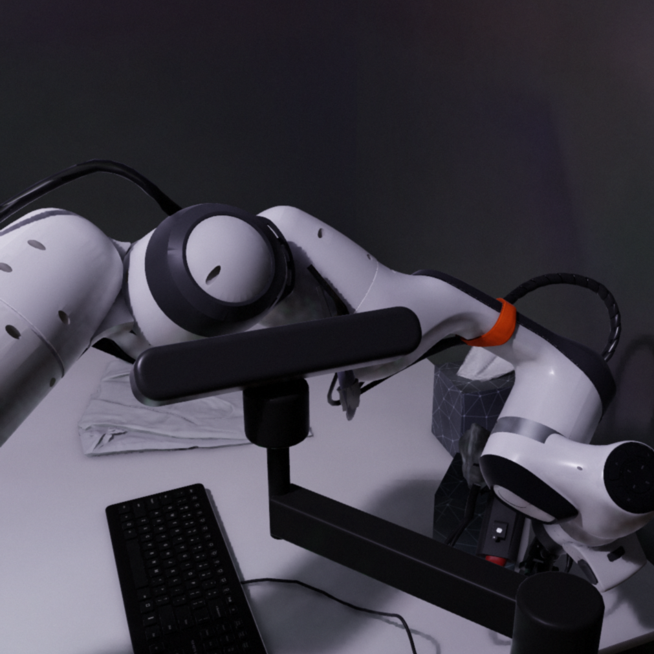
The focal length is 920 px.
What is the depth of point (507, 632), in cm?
51.0
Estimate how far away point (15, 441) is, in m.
1.448
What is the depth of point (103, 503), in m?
1.303
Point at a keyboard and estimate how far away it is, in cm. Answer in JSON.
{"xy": [191, 587], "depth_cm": 112.2}
